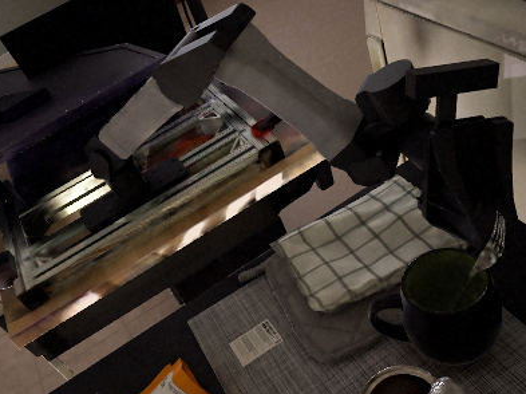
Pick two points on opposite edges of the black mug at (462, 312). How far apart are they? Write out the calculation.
True size: about 11.3 cm
Edge pixels: (401, 280), (500, 332)
Size in pixels = sqrt((500 - 401)^2 + (332 - 280)^2) = 112 px
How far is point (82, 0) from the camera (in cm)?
120.8
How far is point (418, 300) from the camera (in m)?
0.675
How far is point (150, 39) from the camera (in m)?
1.358
